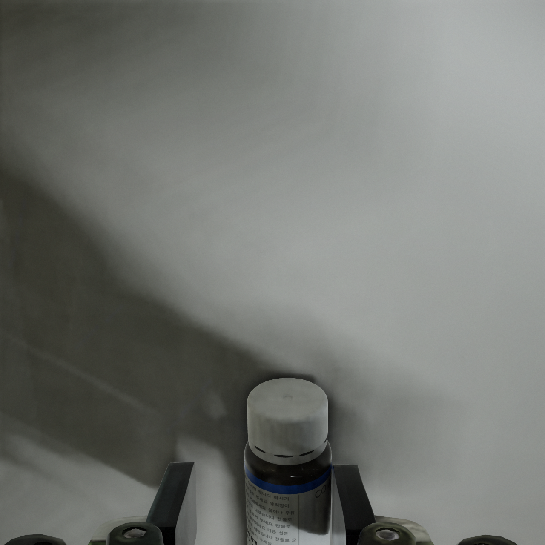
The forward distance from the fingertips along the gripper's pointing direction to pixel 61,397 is 0.3 inches.
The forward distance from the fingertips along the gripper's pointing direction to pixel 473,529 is 0.7 inches.
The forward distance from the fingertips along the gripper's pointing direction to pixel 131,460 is 0.5 inches.
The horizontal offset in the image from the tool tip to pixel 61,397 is 2.3 inches to the left.
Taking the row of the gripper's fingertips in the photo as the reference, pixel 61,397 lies above it.
